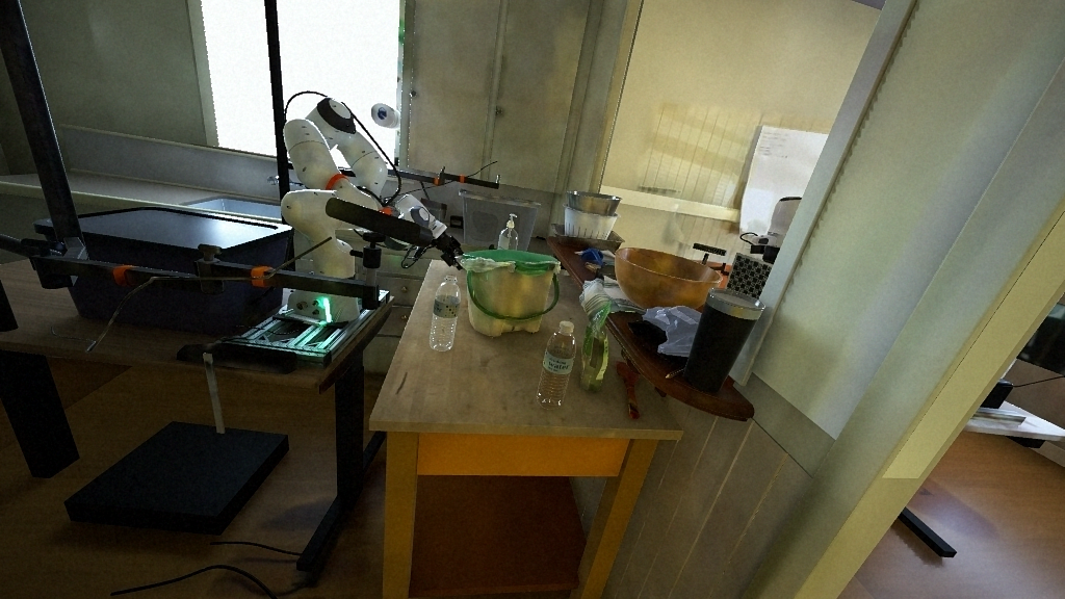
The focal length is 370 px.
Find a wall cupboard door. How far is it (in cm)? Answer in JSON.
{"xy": [528, 137], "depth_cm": 198.3}
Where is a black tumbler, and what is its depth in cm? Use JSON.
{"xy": [723, 342], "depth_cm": 63.0}
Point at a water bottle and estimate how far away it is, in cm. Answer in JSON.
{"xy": [547, 388], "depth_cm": 76.5}
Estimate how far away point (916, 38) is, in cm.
46.8
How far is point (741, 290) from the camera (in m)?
1.509
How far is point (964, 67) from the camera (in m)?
0.418
